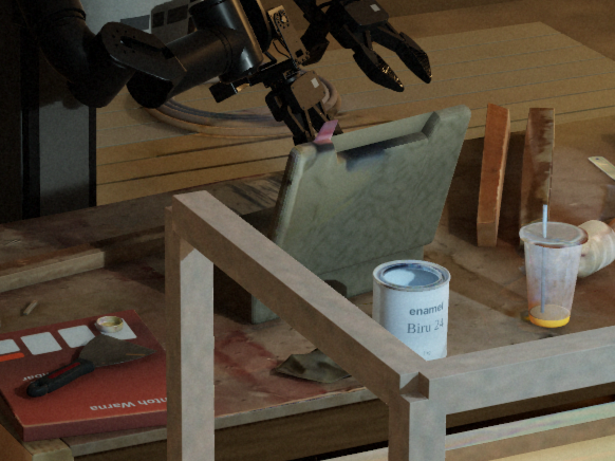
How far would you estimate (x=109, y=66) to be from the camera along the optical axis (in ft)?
14.024

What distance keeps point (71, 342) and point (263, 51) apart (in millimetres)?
588

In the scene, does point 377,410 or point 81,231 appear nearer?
point 377,410

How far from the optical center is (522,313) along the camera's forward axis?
4.438 meters

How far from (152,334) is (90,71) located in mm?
387

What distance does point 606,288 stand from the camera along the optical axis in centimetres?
453.6

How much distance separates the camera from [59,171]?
15.913 ft

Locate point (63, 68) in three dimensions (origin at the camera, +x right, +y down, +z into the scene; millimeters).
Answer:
(-349, -233, 4304)

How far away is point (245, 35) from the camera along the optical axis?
4.483 metres

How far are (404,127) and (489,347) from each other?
34.1 centimetres

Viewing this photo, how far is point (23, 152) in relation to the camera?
480.5 cm

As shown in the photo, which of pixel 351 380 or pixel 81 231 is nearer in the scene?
pixel 351 380

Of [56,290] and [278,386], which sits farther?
[56,290]

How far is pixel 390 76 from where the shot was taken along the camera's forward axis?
470.2 cm

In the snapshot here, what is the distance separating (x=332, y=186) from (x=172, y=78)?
0.276 m

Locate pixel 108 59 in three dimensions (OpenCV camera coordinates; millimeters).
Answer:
(-283, -243, 4269)

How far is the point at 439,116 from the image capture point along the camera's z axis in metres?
4.363
